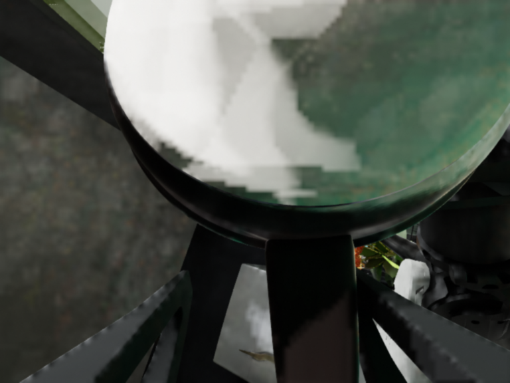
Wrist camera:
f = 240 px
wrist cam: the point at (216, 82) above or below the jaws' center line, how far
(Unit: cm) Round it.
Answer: up 8
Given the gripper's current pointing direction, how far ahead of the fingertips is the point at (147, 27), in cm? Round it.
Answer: 4
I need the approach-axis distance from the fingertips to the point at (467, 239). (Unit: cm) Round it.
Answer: 4
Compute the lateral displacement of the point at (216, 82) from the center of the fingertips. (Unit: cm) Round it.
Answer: left 2
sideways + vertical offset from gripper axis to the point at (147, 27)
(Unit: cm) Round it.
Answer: left 5; up 10
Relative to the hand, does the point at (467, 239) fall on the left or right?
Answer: right
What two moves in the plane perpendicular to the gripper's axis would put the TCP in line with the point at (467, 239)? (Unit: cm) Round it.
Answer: right 13; down 1
